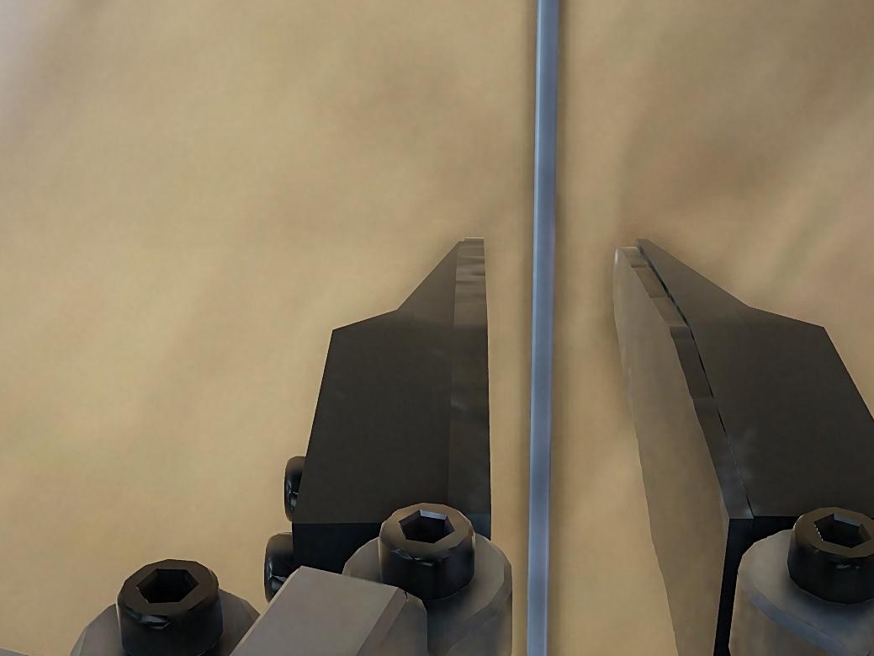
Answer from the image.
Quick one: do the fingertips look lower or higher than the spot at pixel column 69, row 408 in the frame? The fingertips are higher in the frame.
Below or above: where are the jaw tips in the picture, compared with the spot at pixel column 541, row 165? The jaw tips appear below the spot at pixel column 541, row 165 in the picture.
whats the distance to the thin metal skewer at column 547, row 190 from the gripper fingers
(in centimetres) Distance is 1.0 centimetres.
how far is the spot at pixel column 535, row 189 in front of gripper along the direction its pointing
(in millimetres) 9 millimetres in the pointing direction.
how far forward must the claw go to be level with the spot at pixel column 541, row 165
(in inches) 0.4 inches.
